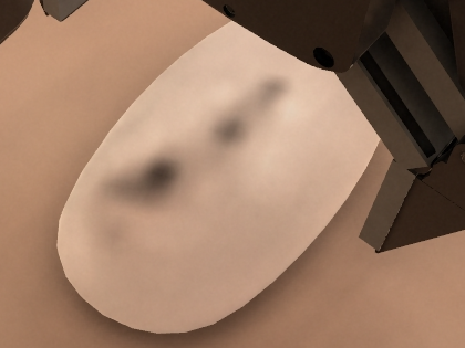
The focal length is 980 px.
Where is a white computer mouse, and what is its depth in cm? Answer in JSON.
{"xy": [148, 246], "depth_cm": 24.2}
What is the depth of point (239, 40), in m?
0.277
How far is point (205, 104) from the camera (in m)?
0.261
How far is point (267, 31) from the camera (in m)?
0.188
